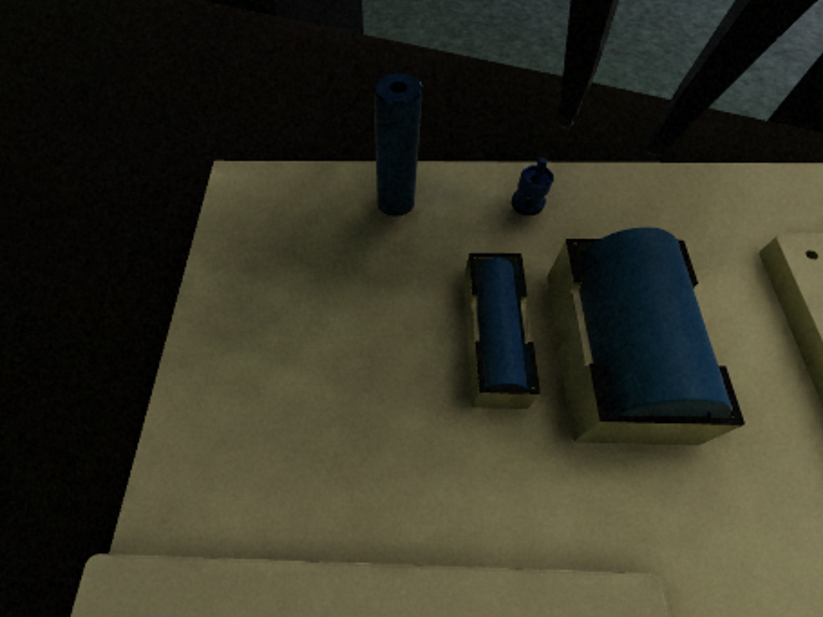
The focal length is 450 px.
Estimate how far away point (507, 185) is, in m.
0.193
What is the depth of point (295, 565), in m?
0.118
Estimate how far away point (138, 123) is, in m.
0.226
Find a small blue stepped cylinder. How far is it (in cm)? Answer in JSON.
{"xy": [530, 178], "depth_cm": 17.6}
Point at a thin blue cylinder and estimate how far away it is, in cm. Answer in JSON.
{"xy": [494, 350], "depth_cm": 14.4}
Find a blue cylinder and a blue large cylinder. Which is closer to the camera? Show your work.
Blue cylinder: pixel (404, 98), depth ≈ 14.3 cm
Blue large cylinder: pixel (671, 368), depth ≈ 12.0 cm
Compare the depths: 12.0 < 14.3
Closer to the camera: blue large cylinder
